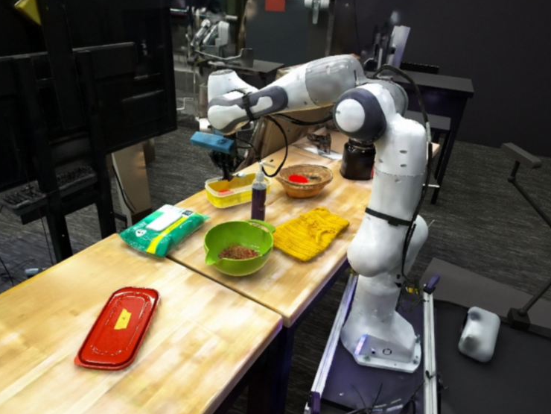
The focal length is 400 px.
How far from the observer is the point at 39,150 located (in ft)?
5.578

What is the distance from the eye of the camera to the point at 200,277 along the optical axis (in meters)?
1.075

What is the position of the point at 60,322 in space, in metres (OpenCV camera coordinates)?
(-0.483, 0.260, 0.905)

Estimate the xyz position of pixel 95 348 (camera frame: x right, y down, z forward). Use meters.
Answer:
(-0.373, 0.293, 0.834)

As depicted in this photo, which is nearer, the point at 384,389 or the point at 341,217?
the point at 384,389

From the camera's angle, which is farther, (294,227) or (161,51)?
(161,51)

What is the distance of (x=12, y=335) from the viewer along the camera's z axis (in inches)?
34.04

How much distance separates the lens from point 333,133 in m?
2.155

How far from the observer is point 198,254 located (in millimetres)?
1162

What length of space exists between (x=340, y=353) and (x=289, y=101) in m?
0.687

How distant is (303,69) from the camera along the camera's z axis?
940 mm

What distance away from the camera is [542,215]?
1385 mm

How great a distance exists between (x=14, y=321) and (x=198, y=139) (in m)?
0.643

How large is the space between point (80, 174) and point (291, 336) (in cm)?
141.4

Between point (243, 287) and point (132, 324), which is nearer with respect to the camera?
point (132, 324)

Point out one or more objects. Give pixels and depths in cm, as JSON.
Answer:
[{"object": "purple pump bottle", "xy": [255, 204], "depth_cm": 128.1}, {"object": "green bowl", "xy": [249, 240], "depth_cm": 117.8}, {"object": "yellow cloth", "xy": [303, 240], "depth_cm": 123.1}, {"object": "red flat lid", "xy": [106, 347], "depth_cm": 83.7}]

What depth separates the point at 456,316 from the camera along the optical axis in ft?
4.232

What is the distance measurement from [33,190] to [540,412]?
200.1cm
